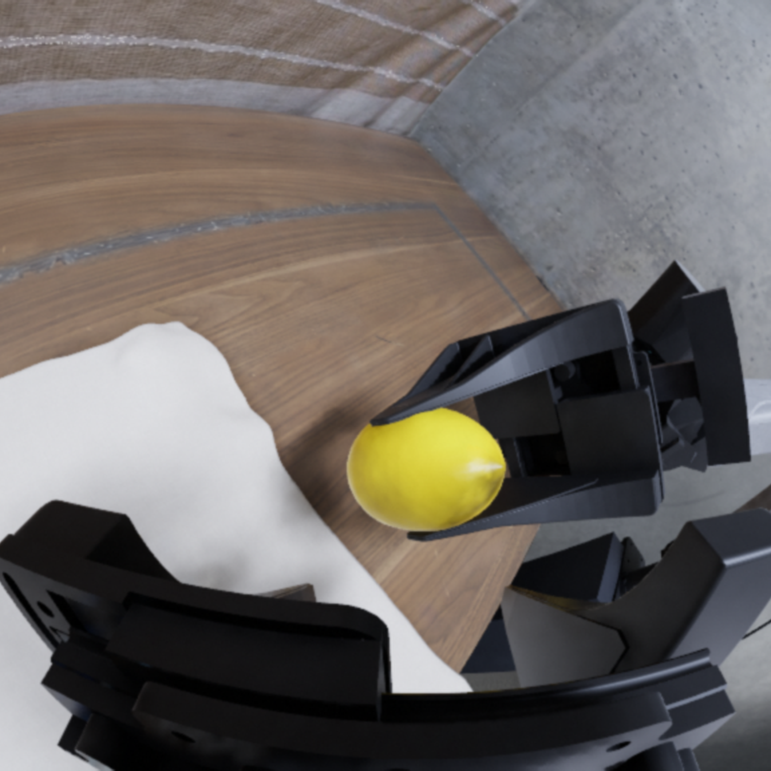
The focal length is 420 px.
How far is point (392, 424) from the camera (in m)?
0.179
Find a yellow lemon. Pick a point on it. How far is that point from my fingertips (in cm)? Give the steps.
Where the fingertips would meet: pixel (408, 596), depth ≈ 14.7 cm
Yellow lemon: pixel (408, 465), depth ≈ 16.3 cm
Ahead = object depth − fingertip depth = 16.3 − 14.7 = 1.6 cm
Right of the fingertips ≈ 0.0 cm
Down from the fingertips ≈ -5.0 cm
Straight-line distance = √(ahead² + right² + down²) = √(1.6² + 0.0² + (-5.0)²) = 5.2 cm
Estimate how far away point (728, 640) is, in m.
0.048
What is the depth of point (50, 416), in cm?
19.4
